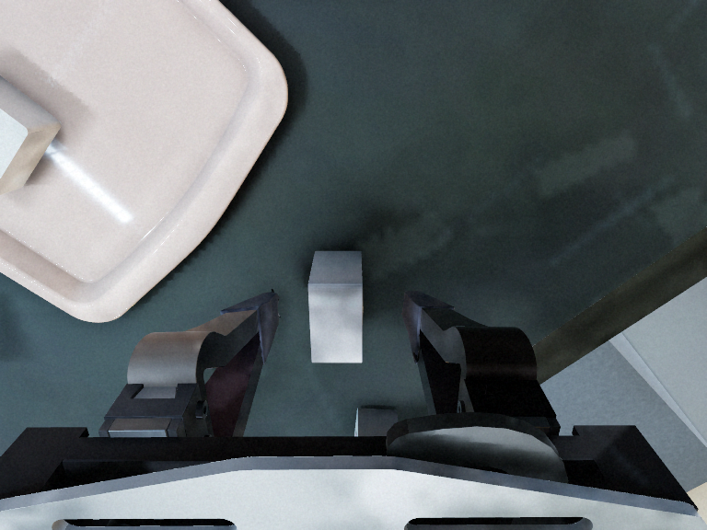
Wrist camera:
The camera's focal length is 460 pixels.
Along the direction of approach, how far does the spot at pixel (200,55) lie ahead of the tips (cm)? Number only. 2.4
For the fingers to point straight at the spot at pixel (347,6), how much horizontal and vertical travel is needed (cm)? right by 0.3, up by 11.4
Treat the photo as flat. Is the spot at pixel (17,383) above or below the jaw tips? below
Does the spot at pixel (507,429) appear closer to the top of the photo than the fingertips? no
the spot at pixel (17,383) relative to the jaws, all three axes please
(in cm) left by 17.0, down by 5.8, forward by 2.8
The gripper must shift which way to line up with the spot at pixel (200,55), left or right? left
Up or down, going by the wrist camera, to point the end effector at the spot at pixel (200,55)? up
